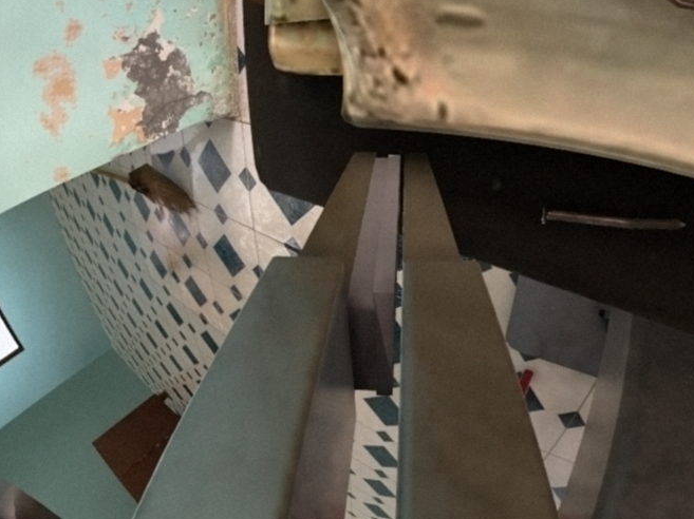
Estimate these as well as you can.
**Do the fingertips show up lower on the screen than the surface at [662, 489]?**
no

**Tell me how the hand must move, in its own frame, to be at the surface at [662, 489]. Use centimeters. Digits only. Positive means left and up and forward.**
[-16.9, -19.1, 0.8]

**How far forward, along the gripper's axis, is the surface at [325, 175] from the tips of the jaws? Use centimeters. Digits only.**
4.2

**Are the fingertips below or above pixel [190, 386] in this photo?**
above

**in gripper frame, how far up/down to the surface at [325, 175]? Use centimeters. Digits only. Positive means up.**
-1.4

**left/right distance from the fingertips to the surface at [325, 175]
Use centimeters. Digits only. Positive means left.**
2.1

